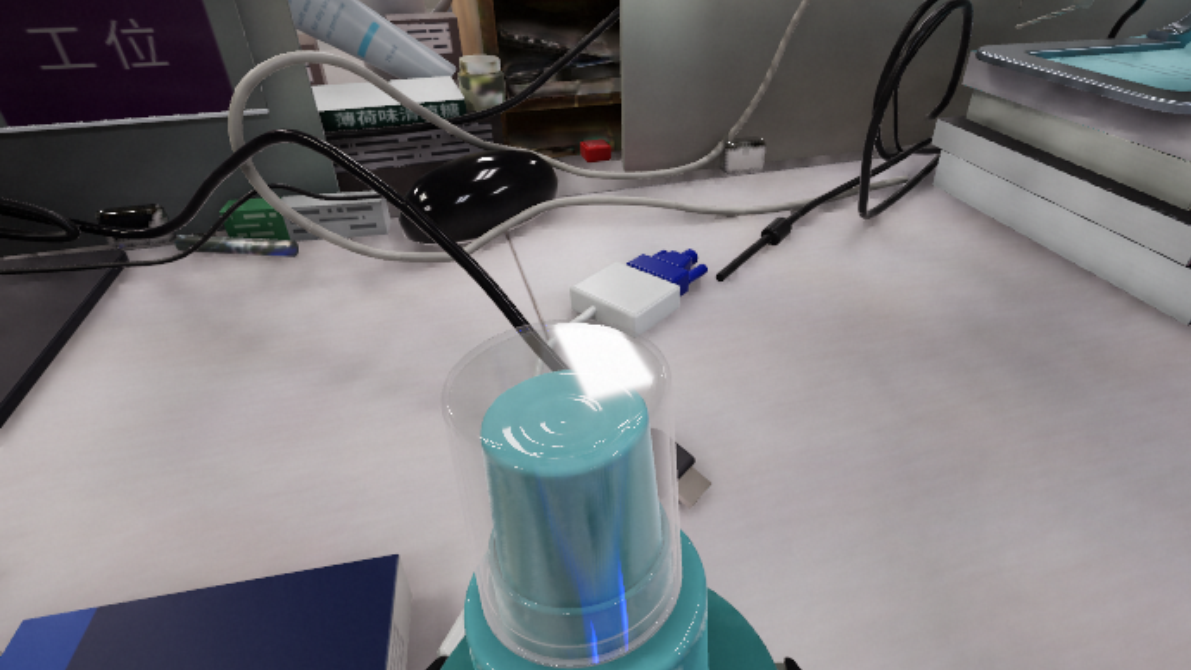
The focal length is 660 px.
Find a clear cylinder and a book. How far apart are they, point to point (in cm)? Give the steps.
Clear cylinder: at (554, 475), depth ≈ 4.8 cm
Book: at (1145, 273), depth ≈ 37.0 cm
Gap in the image plane ≈ 28.3 cm
Depth gap = 37.0 - 4.8 = 32.2 cm
Distance = √(gap in the image plane² + depth gap²) = √(28.3² + 32.2²) = 42.9 cm
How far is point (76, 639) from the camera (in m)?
0.175
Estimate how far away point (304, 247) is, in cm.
41.1
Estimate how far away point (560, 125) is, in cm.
59.6
